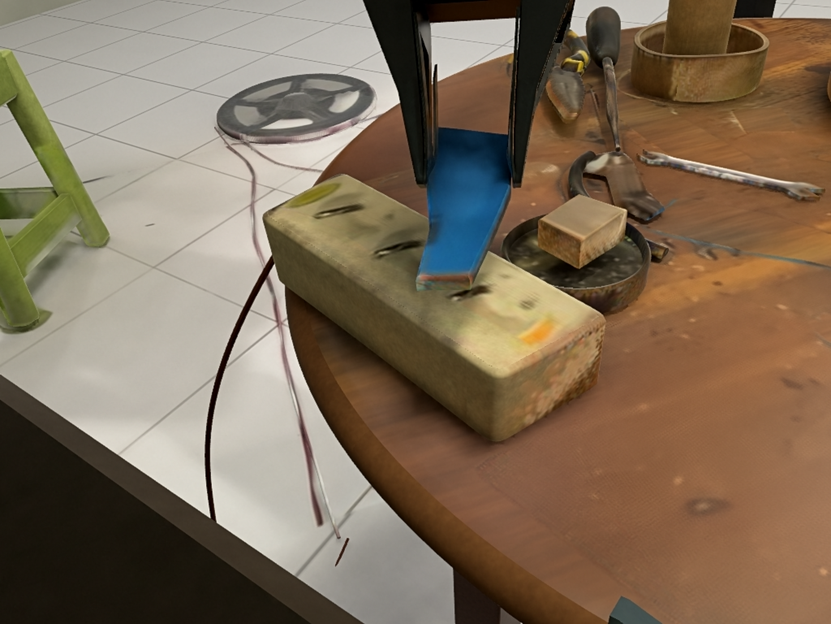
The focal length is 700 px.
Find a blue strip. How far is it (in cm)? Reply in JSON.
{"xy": [455, 211], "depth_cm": 25.2}
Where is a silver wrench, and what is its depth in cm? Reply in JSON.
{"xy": [781, 185], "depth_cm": 37.2}
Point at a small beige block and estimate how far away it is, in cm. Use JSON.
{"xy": [591, 231], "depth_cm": 30.0}
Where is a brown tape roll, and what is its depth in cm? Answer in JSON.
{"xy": [738, 79], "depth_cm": 46.1}
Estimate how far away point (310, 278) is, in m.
0.314
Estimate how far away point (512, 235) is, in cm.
33.8
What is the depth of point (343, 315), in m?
0.305
